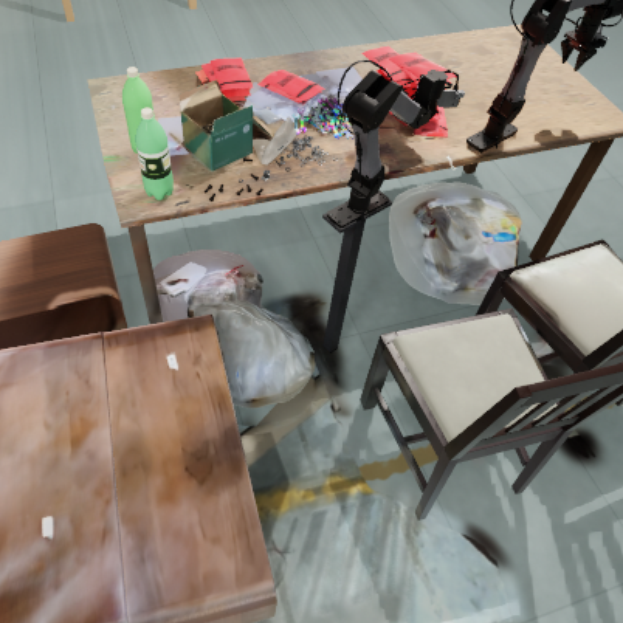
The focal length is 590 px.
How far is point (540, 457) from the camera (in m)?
1.833
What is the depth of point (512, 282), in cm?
203.0
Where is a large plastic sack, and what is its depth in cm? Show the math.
Location: (462, 261)
Endpoints: (390, 238), (517, 247)
Apparent span = √((517 − 390)² + (247 − 238)²) = 127 px
Actual span ≈ 52.0 cm
Depth = focal length × actual span / apparent span = 590 × 52.0 / 127 = 241.6 cm
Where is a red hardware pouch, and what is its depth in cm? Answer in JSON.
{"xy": [284, 79], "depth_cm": 214.7}
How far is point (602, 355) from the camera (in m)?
1.761
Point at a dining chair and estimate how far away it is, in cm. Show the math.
Location: (485, 389)
Endpoints: (499, 310), (541, 469)
Apparent span = √((541 − 499)² + (469 − 310)²) = 164 px
Actual span ≈ 51.2 cm
Depth = focal length × actual span / apparent span = 590 × 51.2 / 164 = 184.2 cm
